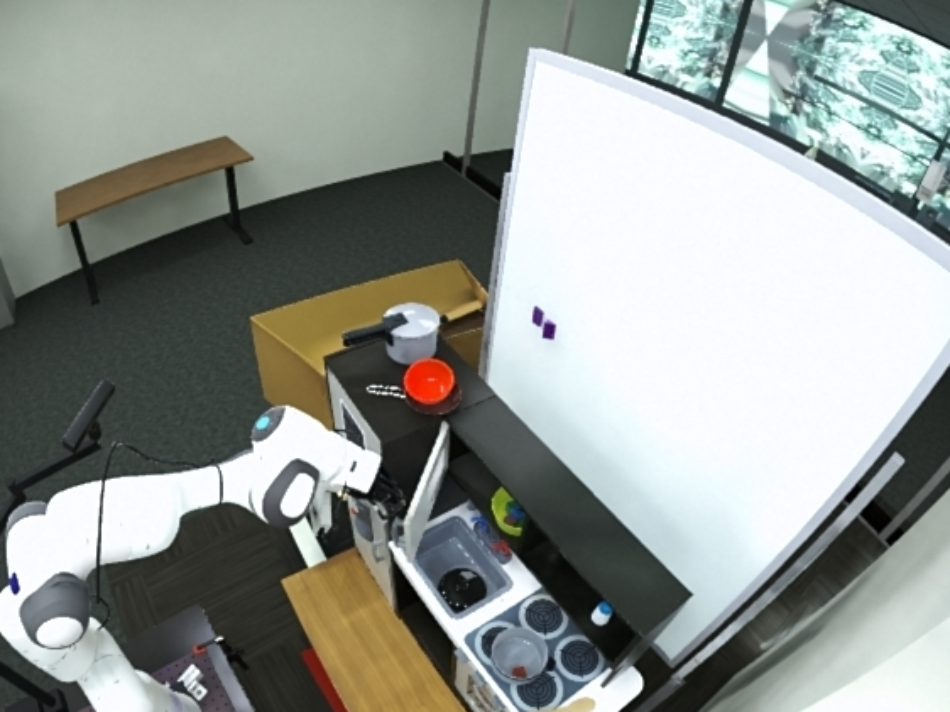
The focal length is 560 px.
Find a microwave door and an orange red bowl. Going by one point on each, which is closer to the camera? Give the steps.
Microwave door: at (411, 523), depth ≈ 100.1 cm
Orange red bowl: at (420, 377), depth ≈ 119.5 cm
Comparison: 100.1 < 119.5
Closer to the camera: microwave door
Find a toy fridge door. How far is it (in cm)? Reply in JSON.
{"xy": [367, 518], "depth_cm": 141.0}
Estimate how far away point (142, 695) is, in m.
0.71
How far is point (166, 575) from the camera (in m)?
1.98
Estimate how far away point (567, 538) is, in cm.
100.3
